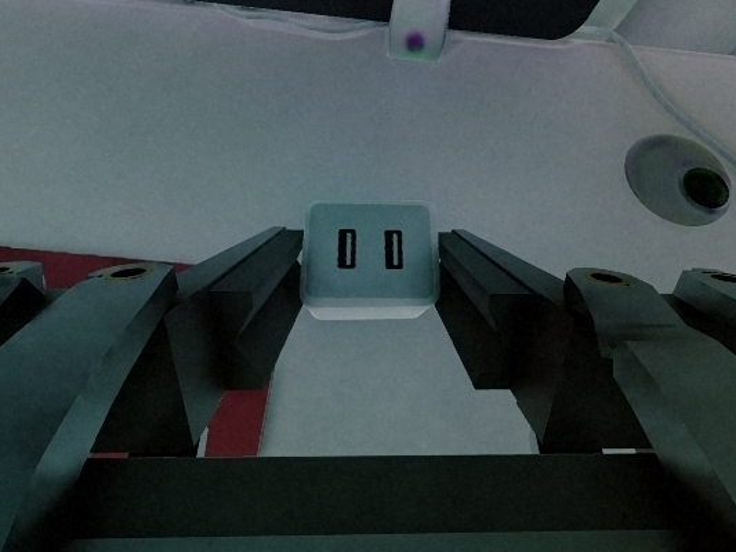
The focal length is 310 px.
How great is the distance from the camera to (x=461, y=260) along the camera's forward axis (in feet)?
0.245

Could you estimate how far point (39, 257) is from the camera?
0.181 meters

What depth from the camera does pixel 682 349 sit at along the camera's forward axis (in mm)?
27

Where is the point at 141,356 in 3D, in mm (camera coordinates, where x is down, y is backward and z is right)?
(11, -44, -31)

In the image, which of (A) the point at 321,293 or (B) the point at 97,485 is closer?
(B) the point at 97,485

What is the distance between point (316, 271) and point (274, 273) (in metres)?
0.023

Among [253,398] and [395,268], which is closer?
[395,268]

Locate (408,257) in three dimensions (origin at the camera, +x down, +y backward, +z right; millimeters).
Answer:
(-6, -92, 12)

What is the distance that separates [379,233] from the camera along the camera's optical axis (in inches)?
3.71

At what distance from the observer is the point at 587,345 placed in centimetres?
4.4

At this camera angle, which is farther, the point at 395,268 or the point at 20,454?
the point at 395,268

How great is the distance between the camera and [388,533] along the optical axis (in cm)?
1.8

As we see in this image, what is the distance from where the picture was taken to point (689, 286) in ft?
0.153

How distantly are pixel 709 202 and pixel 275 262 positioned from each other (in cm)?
27.9

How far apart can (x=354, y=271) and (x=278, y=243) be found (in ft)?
0.075

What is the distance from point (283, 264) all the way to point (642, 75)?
30.7cm

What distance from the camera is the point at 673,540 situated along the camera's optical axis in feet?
0.056
